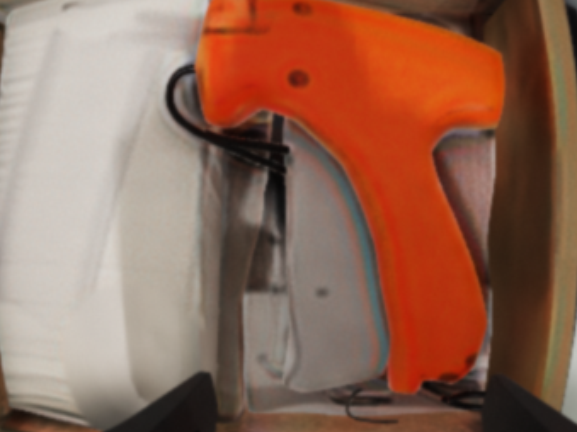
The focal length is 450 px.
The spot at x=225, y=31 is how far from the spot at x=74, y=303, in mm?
Close to 99 mm.
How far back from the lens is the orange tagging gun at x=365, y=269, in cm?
It's about 12.9 cm away.
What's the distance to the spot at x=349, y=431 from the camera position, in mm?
Maybe 142 mm.
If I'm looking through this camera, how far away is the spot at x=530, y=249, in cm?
About 12.2 cm from the camera.
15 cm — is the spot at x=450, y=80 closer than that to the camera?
Yes.
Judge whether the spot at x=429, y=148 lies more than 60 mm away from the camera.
Yes.
